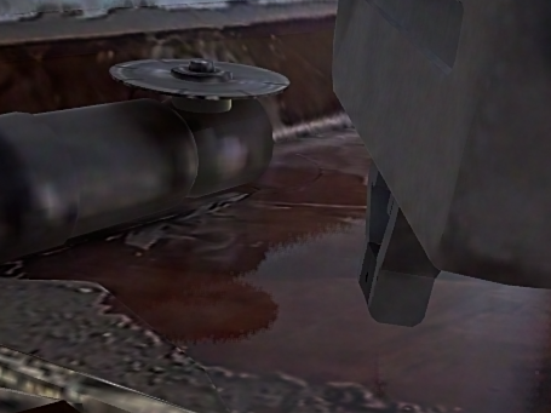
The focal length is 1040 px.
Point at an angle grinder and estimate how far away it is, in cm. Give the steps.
Pixel: (128, 160)
Edges: (75, 107), (114, 224)
Apparent span = sqrt((114 - 75)^2 + (224 - 107)^2) = 123 px
True span: about 7.2 cm
Depth = focal length * true span / apparent span = 1040 * 7.2 / 123 = 60.9 cm
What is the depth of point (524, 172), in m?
0.22
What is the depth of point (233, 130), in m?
0.69
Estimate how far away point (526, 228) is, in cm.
22.6
